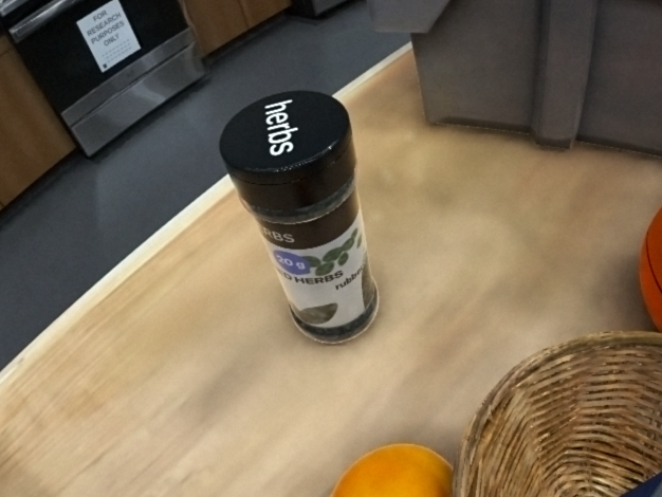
Say which is more distant from the camera: the gray storage bin located at <523, 4> or the point at <350, 217>. Answer: the gray storage bin located at <523, 4>
Say which is more distant from the camera: the point at <306, 234> or the point at <434, 225>. Answer: the point at <434, 225>
Say which is more distant from the camera: the point at <638, 208> or the point at <389, 429>. Answer: the point at <638, 208>
Tell me how far into the scene the point at <538, 51> sits, measured from the camera. Answer: 274 mm
Estimate the distance between the camera and the point at <54, 403>. Answer: 259 mm
